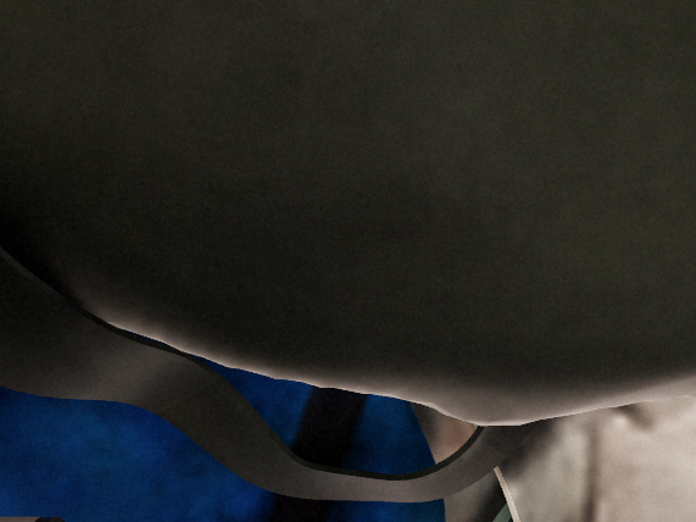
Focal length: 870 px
Q: Let me know the depth of the spot at pixel (51, 238). Tell me briefly.
A: Close to 10.2 centimeters.
Q: How far into the scene is the spot at pixel (293, 189), counting from the camera? Tell me briefly.
A: 8.5 centimeters, roughly.
Q: In this picture, how far from the camera is the spot at pixel (182, 307)? Tell me briefly.
A: The camera is 9.6 centimeters from the spot at pixel (182, 307).
Q: Estimate how far from the lens the spot at pixel (254, 162) is. Tell me briefly.
A: About 8.7 centimeters from the camera.
